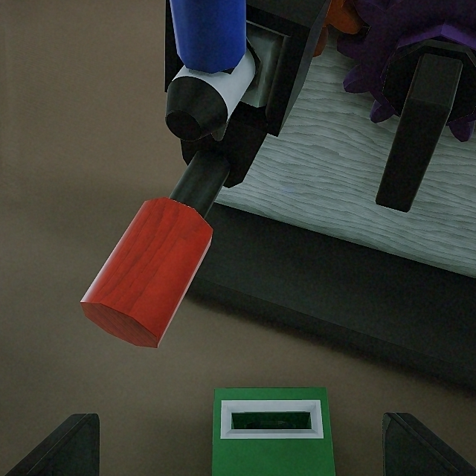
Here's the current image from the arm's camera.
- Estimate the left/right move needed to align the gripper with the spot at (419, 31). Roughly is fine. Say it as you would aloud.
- Five centimetres right
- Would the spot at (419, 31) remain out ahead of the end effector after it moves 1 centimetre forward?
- Yes
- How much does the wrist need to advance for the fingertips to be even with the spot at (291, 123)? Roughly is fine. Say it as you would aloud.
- Nine centimetres
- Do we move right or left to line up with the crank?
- Left
